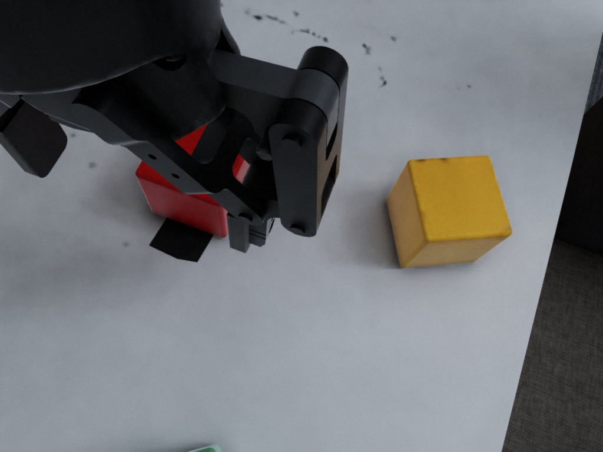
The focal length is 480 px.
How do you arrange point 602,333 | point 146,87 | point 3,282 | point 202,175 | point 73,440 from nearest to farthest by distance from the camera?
point 146,87, point 202,175, point 73,440, point 3,282, point 602,333

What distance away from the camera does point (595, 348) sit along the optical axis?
1.529 ft

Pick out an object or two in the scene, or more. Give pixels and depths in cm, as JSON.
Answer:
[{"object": "yellow block", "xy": [434, 202], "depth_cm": 24.8}]

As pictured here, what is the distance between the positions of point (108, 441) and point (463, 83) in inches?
12.21

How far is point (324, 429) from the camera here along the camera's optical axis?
24.6 centimetres

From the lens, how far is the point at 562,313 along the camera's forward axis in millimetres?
477

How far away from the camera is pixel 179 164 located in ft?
0.435

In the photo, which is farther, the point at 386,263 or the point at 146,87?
the point at 386,263

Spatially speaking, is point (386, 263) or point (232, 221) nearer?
point (232, 221)

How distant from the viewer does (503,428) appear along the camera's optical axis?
0.835 ft

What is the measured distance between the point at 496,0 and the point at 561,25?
0.053 metres

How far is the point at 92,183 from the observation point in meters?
0.285

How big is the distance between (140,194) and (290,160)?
0.189 m

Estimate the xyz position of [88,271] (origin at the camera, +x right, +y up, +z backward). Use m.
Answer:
(-0.117, -0.025, -0.265)

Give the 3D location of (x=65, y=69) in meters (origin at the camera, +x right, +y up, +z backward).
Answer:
(-0.041, 0.027, -0.084)

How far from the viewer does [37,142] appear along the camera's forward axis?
193 mm

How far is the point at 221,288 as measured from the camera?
26.8cm

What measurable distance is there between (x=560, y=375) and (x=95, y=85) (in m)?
0.478
